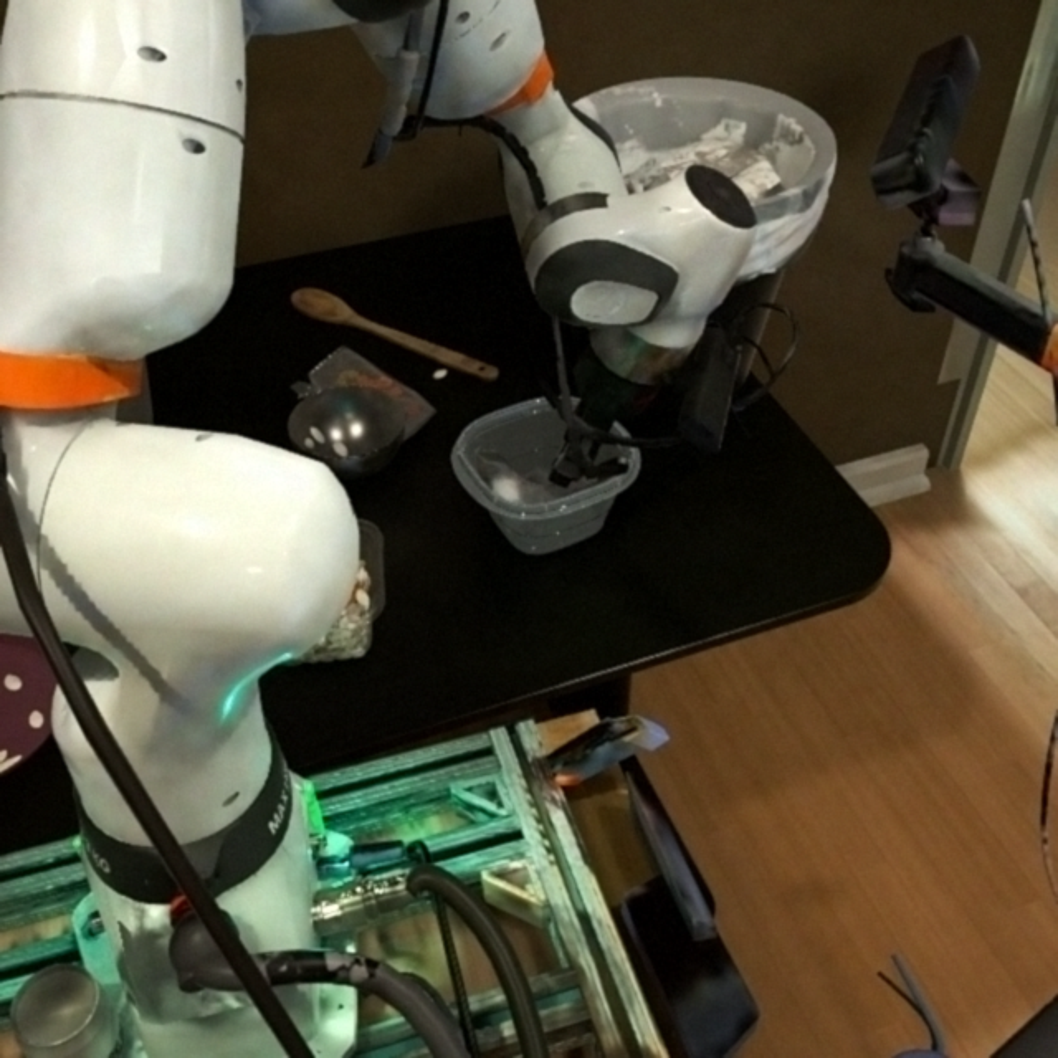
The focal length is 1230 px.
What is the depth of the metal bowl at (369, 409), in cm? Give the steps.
Actual size ≈ 12.5 cm
Edges: (289, 432), (405, 432)
Size in pixels = 405 - 289 = 116 px
Distance = focal length · actual size / size in pixels = 1230 · 12.5 / 116 = 132.5 cm
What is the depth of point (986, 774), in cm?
189.4
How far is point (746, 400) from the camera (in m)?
1.130
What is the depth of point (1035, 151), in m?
1.964
